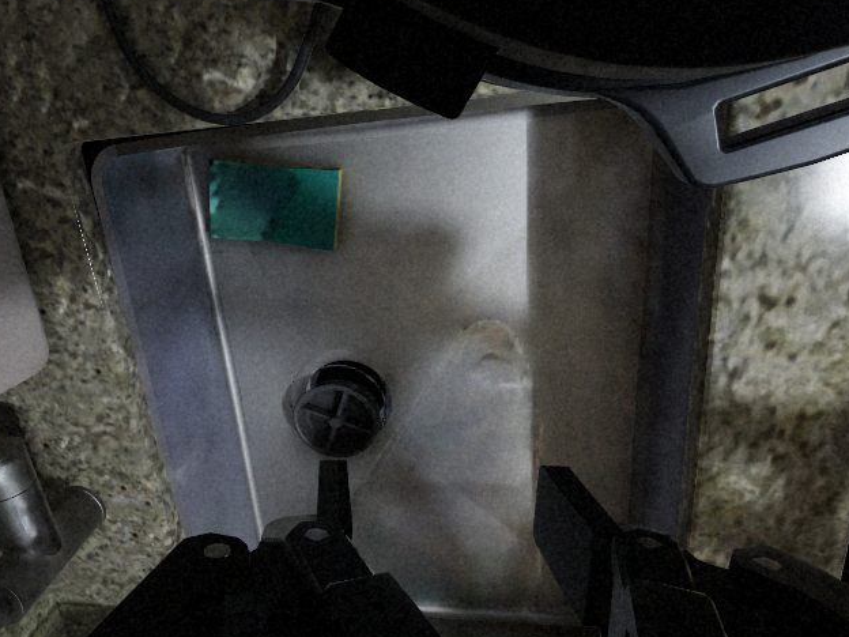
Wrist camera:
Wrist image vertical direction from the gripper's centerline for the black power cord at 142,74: Up.
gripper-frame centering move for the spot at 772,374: Right by 0.235 m and down by 0.021 m.
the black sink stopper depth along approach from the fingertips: 0.414 m.
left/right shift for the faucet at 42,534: Left by 0.234 m.
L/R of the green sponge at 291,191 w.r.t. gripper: Left.
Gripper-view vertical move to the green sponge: Up.
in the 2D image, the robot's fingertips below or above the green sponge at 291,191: Below.
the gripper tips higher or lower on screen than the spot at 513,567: Higher.
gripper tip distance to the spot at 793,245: 0.300 m.
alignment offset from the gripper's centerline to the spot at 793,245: Right by 0.227 m and up by 0.056 m.
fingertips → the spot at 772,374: 0.310 m.
